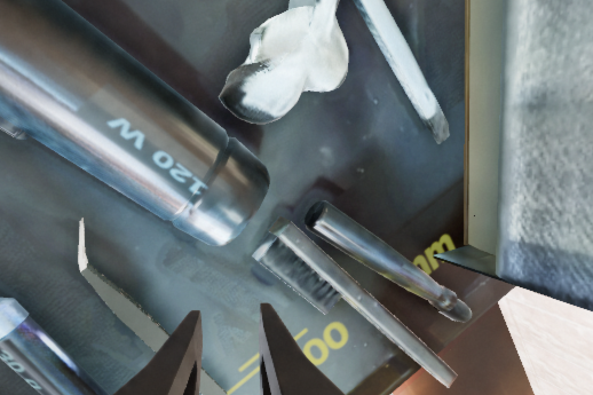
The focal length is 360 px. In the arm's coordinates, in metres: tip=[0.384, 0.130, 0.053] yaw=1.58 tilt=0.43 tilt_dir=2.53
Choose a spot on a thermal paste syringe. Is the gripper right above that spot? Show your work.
Thermal paste syringe: at (42, 371)
Spot straight below the gripper: (198, 264)
Gap right in the image ~ -0.067 m
Gap up in the image ~ -0.036 m
Image right, in the arm's axes = (cos(yaw), sin(yaw)) = (cos(1.58), sin(1.58)) = (-0.009, 1.000)
Image up, in the arm's axes = (-sin(yaw), cos(yaw)) = (-1.000, -0.009)
Move = gap right * image right + gap up * image up = -0.067 * (-0.009, 1.000) + (-0.036) * (-1.000, -0.009) = (0.037, -0.067) m
New position = tip + move = (0.384, 0.130) + (0.037, -0.067) = (0.421, 0.063) m
Distance to move = sqrt(0.037**2 + (-0.067)**2) = 0.077 m
Lined up (within 0.02 m)? 0.077 >= 0.02, so no
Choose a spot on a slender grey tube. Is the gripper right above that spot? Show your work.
Slender grey tube: at (324, 223)
Spot straight below the gripper: (198, 264)
Gap right in the image ~ 0.057 m
Gap up in the image ~ 0.020 m
Image right, in the arm's axes = (cos(yaw), sin(yaw)) = (cos(1.58), sin(1.58)) = (-0.009, 1.000)
Image up, in the arm's axes = (-sin(yaw), cos(yaw)) = (-1.000, -0.009)
Move = gap right * image right + gap up * image up = 0.057 * (-0.009, 1.000) + 0.020 * (-1.000, -0.009) = (-0.021, 0.057) m
New position = tip + move = (0.384, 0.130) + (-0.021, 0.057) = (0.363, 0.187) m
Distance to move = sqrt((-0.021)**2 + 0.057**2) = 0.061 m
Lined up (within 0.02 m)? 0.061 >= 0.02, so no
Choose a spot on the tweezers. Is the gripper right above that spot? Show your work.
Tweezers: at (140, 315)
Spot straight below the gripper: (198, 264)
Gap right in the image ~ -0.028 m
Gap up in the image ~ -0.021 m
Image right, in the arm's axes = (cos(yaw), sin(yaw)) = (cos(1.58), sin(1.58)) = (-0.009, 1.000)
Image up, in the arm's axes = (-sin(yaw), cos(yaw)) = (-1.000, -0.009)
Move = gap right * image right + gap up * image up = -0.028 * (-0.009, 1.000) + (-0.021) * (-1.000, -0.009) = (0.021, -0.028) m
New position = tip + move = (0.384, 0.130) + (0.021, -0.028) = (0.405, 0.102) m
Distance to move = sqrt(0.021**2 + (-0.028)**2) = 0.035 m
Lined up (within 0.02 m)? 0.035 >= 0.02, so no
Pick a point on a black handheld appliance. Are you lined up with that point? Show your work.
Black handheld appliance: at (42, 80)
Spot straight below the gripper: (198, 264)
Gap right in the image ~ -0.050 m
Gap up in the image ~ 0.070 m
Image right, in the arm's axes = (cos(yaw), sin(yaw)) = (cos(1.58), sin(1.58)) = (-0.009, 1.000)
Image up, in the arm's axes = (-sin(yaw), cos(yaw)) = (-1.000, -0.009)
Move = gap right * image right + gap up * image up = -0.050 * (-0.009, 1.000) + 0.070 * (-1.000, -0.009) = (-0.070, -0.051) m
New position = tip + move = (0.384, 0.130) + (-0.070, -0.051) = (0.314, 0.079) m
Distance to move = sqrt((-0.070)**2 + (-0.051)**2) = 0.087 m
Lined up (within 0.02 m)? 0.087 >= 0.02, so no
